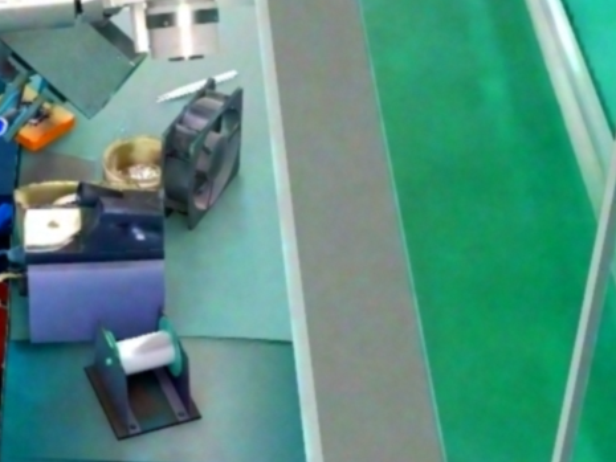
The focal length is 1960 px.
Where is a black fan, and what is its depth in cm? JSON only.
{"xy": [205, 126], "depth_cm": 219.7}
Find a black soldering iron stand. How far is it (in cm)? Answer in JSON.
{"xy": [138, 233], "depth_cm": 204.6}
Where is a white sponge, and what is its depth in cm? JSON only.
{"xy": [64, 227], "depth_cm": 207.7}
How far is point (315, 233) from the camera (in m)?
0.94
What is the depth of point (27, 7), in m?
1.72
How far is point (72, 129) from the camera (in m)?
2.39
